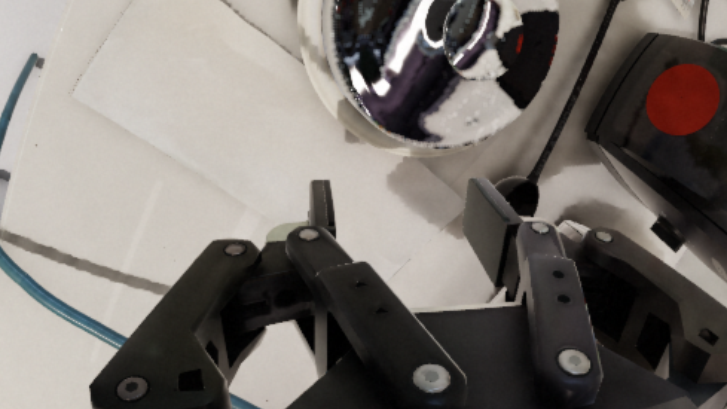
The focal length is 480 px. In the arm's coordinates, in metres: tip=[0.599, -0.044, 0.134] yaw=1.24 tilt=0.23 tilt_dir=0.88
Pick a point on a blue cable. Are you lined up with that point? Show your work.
Blue cable: pixel (97, 327)
Where the gripper would land: (327, 114)
Gap right in the picture ~ -0.137 m
Gap up in the picture ~ -0.085 m
Picture right, in the arm's axes = (cos(yaw), sin(yaw)) = (cos(1.24), sin(1.24)) = (0.325, 0.946)
Picture up, in the arm's axes = (-sin(yaw), cos(yaw)) = (-0.946, 0.325)
Move = gap right * picture right + gap up * picture up = -0.137 * (0.325, 0.946) + (-0.085) * (-0.946, 0.325) = (0.036, -0.157) m
Goal = tip + move = (0.599, -0.044) + (0.036, -0.157) = (0.635, -0.201) m
Length of the move = sqrt(0.036**2 + (-0.157)**2) = 0.161 m
Lined up (within 0.02 m)? 0.161 >= 0.02, so no
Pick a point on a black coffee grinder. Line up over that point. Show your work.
Black coffee grinder: pixel (702, 155)
Where the gripper would land: (327, 114)
Gap right in the picture ~ 0.189 m
Gap up in the picture ~ 0.003 m
Picture right, in the arm's axes = (cos(yaw), sin(yaw)) = (cos(1.24), sin(1.24)) = (0.325, 0.946)
Picture up, in the arm's axes = (-sin(yaw), cos(yaw)) = (-0.946, 0.325)
Move = gap right * picture right + gap up * picture up = 0.189 * (0.325, 0.946) + 0.003 * (-0.946, 0.325) = (0.059, 0.180) m
Goal = tip + move = (0.599, -0.044) + (0.059, 0.180) = (0.658, 0.136) m
Length of the move = sqrt(0.059**2 + 0.180**2) = 0.189 m
Lined up before moving (within 0.02 m)? 0.189 >= 0.02, so no
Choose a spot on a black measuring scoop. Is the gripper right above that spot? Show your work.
Black measuring scoop: pixel (519, 195)
Where the gripper would land: (327, 114)
Gap right in the picture ~ 0.132 m
Gap up in the picture ~ -0.065 m
Picture right, in the arm's axes = (cos(yaw), sin(yaw)) = (cos(1.24), sin(1.24)) = (0.325, 0.946)
Picture up, in the arm's axes = (-sin(yaw), cos(yaw)) = (-0.946, 0.325)
Move = gap right * picture right + gap up * picture up = 0.132 * (0.325, 0.946) + (-0.065) * (-0.946, 0.325) = (0.104, 0.104) m
Goal = tip + move = (0.599, -0.044) + (0.104, 0.104) = (0.703, 0.060) m
Length of the move = sqrt(0.104**2 + 0.104**2) = 0.147 m
Lined up (within 0.02 m)? 0.147 >= 0.02, so no
